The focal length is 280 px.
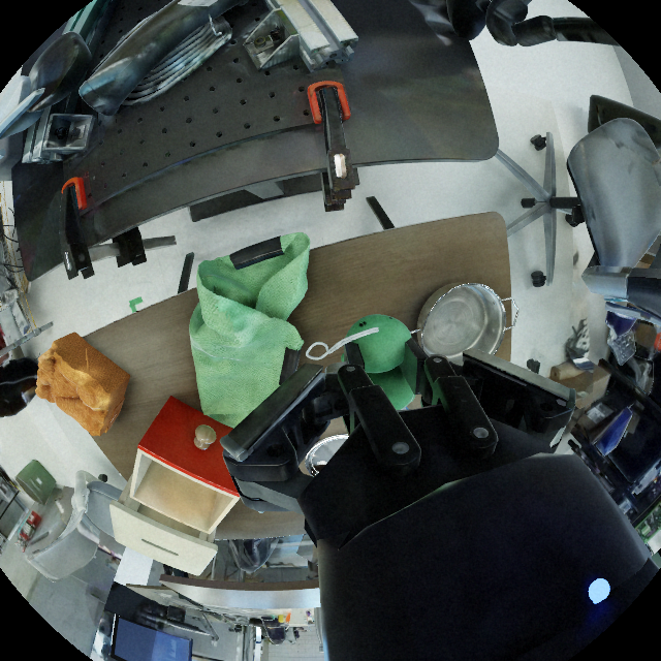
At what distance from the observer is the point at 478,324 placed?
0.28 metres

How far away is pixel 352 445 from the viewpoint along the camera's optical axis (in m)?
0.08

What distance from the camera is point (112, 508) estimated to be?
0.723ft

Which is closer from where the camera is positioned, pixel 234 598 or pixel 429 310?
pixel 429 310

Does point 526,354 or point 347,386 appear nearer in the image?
point 347,386

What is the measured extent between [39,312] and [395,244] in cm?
169.7

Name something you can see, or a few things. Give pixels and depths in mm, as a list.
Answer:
- grey office chair (628, 230): 410 mm
- wooden drawer (193, 451): 245 mm
- light grey chair (81, 524): 650 mm
- green cloth (238, 336): 195 mm

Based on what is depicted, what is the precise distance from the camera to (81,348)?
0.24 meters

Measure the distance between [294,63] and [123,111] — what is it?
0.17 meters

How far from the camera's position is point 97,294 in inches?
35.66

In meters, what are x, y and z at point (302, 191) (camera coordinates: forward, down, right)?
(0.831, -0.451, -0.092)

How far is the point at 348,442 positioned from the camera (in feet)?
0.28

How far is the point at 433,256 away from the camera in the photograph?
254 mm

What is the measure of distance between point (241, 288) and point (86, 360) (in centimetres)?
21.6

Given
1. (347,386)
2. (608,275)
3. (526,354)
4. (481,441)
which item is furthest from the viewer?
(526,354)

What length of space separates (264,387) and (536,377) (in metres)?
0.24

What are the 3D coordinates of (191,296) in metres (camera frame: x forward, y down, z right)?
(0.251, -0.033, -0.136)

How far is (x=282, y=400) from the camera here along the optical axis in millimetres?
98
